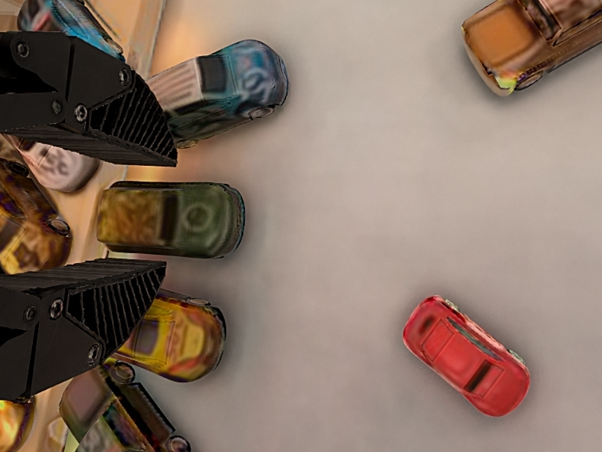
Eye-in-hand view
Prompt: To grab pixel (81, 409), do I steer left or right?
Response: left

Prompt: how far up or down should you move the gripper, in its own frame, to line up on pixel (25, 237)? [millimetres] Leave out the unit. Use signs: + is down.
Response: 10

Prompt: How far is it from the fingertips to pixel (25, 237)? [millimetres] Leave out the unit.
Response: 55

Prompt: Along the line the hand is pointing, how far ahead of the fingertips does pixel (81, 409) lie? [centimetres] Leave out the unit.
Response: 1.3

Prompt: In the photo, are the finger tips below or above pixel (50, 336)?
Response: above

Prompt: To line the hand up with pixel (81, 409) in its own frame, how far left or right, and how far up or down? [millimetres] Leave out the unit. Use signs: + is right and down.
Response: -27, 80

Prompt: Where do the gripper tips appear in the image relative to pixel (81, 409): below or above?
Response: above

